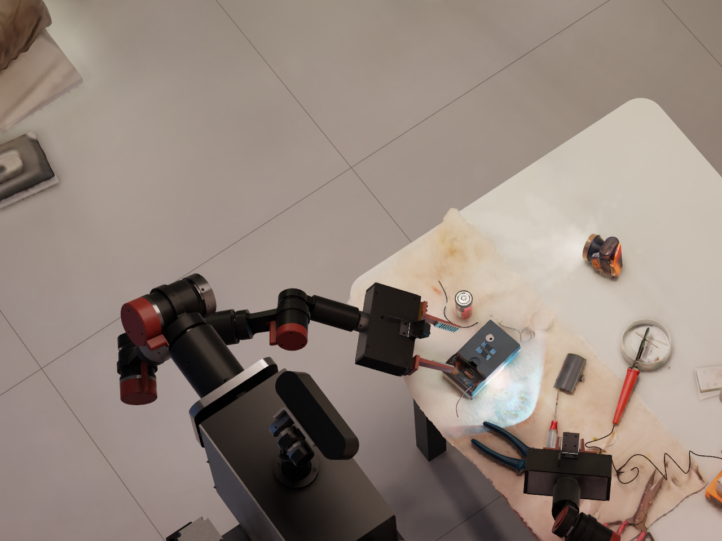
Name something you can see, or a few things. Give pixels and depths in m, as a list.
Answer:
- dark grey rectangular box [484, 359]: 4.470 m
- blue handled pliers [511, 462]: 4.403 m
- red handled scissors [645, 501]: 4.375 m
- red battery [461, 304]: 4.492 m
- headlamp [608, 252]: 4.510 m

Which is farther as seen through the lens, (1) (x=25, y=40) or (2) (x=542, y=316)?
(1) (x=25, y=40)

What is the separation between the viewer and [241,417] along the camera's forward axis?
3.870 m

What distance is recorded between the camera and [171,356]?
158.02 inches

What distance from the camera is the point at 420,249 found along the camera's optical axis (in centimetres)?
460.3

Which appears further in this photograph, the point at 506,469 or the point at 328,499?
the point at 506,469

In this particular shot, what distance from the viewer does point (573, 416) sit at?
4454 millimetres

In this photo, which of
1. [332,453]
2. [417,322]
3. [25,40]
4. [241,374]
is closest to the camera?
[332,453]

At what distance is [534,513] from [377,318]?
431mm

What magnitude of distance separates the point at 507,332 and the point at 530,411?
0.155m

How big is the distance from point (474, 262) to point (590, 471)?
23.26 inches

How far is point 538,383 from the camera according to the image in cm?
448.3

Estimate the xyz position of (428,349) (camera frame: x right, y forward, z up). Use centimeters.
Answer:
(12.0, 451.9, -14.0)

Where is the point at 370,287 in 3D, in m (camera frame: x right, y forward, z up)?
(0.017, 4.407, -0.029)

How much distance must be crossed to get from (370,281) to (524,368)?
322mm

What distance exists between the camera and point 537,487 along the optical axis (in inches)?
162.96

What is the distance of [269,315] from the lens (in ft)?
14.128

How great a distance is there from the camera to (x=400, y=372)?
14.357 ft
